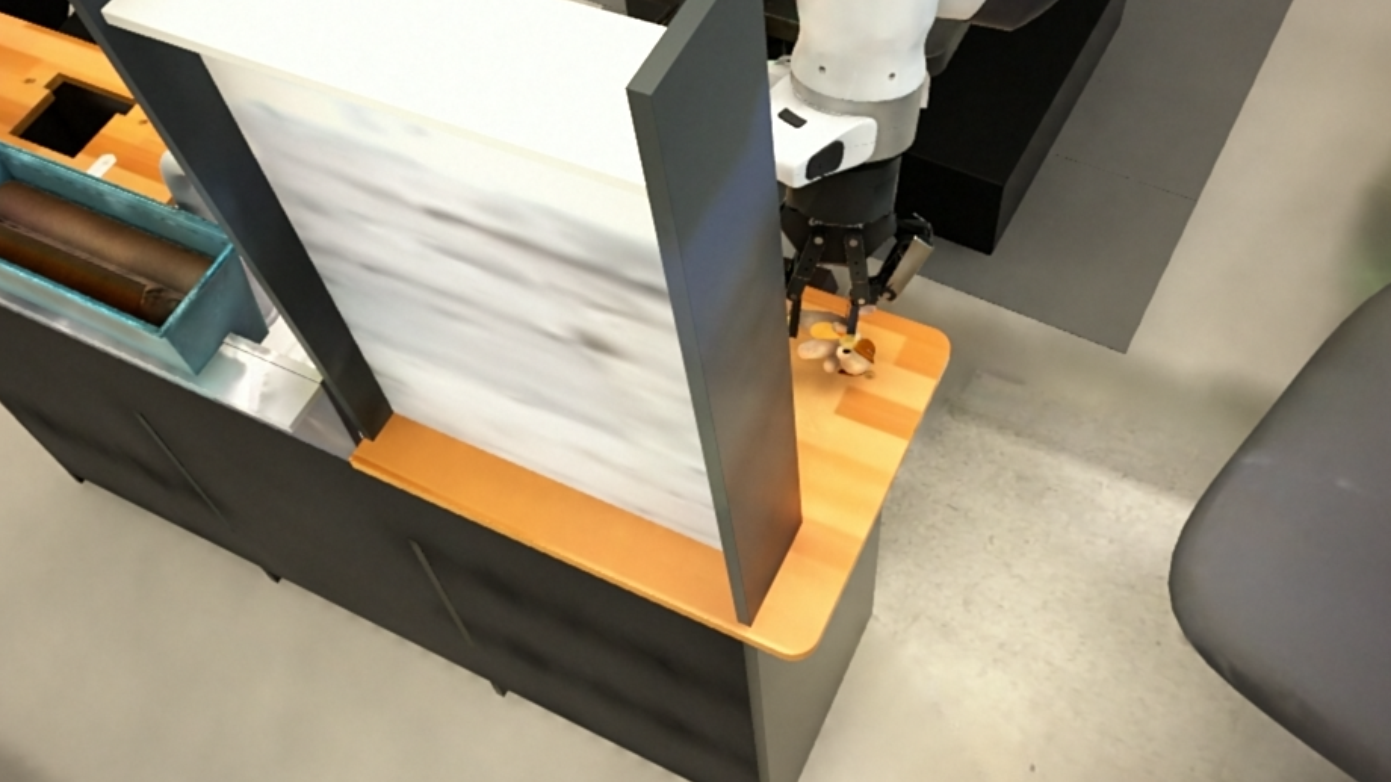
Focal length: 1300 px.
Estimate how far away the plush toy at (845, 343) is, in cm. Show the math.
Actual span ~ 5.0 cm
Opposite edges: (810, 339), (875, 348)
Span in pixels = sqrt((875 - 810)**2 + (348 - 339)**2) = 66 px
Depth = focal length * actual span / span in pixels = 1300 * 5.0 / 66 = 98.5 cm
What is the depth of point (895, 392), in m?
1.017
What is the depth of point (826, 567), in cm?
94.0
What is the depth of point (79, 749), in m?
1.546
